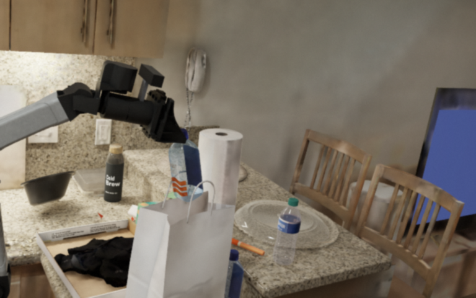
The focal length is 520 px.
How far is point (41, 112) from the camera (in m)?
1.059
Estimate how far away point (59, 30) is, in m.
1.768
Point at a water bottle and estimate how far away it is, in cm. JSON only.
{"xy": [187, 164], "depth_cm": 122.8}
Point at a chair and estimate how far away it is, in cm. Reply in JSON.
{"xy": [443, 198], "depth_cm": 210.2}
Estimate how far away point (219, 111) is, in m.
2.583
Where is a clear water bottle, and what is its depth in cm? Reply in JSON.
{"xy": [283, 244], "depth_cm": 152.4}
